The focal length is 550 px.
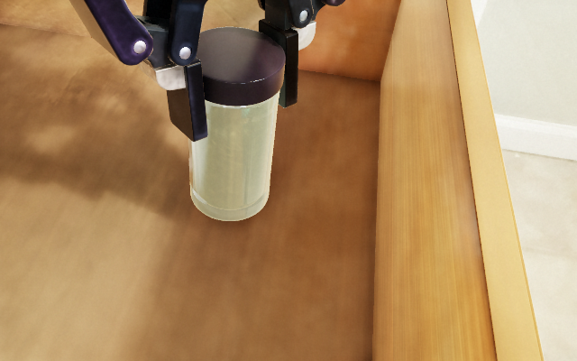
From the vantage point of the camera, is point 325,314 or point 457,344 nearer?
point 457,344

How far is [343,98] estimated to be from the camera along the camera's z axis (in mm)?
388

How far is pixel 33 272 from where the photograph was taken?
10.58 inches

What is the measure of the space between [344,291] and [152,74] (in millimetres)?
142

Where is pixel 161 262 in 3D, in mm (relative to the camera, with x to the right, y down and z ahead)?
(-65, 42, 279)

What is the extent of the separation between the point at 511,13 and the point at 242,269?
1060 mm

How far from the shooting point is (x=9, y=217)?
29.1 centimetres

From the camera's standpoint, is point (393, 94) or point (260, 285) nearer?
point (260, 285)

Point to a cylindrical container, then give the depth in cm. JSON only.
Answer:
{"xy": [247, 130], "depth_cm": 23.9}

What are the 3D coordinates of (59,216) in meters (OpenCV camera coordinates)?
(-0.123, 0.019, 0.294)

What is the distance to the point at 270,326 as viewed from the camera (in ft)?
0.850

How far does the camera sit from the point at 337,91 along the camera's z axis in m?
0.393

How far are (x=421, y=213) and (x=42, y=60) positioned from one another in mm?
309

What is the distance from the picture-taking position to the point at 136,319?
25.6 cm

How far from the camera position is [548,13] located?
3.693ft

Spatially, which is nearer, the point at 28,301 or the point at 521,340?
the point at 521,340

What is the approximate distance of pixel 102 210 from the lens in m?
0.299

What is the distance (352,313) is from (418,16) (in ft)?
0.499
